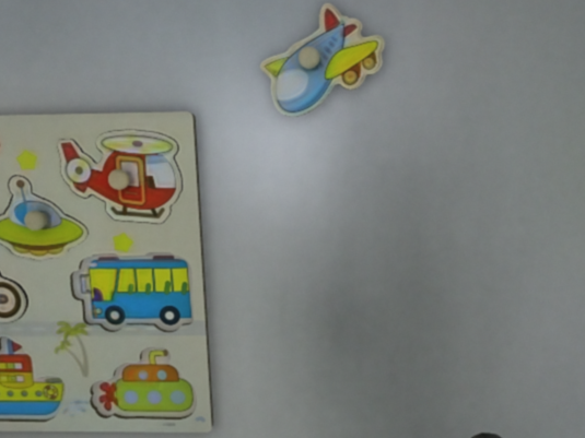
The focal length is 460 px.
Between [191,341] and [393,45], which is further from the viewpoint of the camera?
[191,341]

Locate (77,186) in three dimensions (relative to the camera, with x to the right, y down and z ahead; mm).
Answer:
(-142, -22, 307)

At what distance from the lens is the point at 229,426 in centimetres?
33.1

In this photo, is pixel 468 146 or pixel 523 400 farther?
pixel 523 400

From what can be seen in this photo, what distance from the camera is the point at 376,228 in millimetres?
304

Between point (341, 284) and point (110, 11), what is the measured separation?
232mm

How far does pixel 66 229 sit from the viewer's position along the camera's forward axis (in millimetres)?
312

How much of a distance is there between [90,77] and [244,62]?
10.2 cm

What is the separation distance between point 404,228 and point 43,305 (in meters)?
0.25

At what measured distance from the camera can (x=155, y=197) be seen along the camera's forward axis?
0.999ft

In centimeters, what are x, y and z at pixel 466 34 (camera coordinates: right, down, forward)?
(10.9, -11.5, 28.3)

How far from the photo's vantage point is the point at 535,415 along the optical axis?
0.31m

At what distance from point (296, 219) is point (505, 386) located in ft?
0.61

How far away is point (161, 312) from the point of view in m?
0.32

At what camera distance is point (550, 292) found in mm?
300

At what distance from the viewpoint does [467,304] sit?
1.003 feet

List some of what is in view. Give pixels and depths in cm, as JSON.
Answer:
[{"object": "wooden vehicle puzzle board", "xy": [89, 355], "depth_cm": 32.4}]

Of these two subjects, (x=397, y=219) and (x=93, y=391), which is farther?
(x=93, y=391)
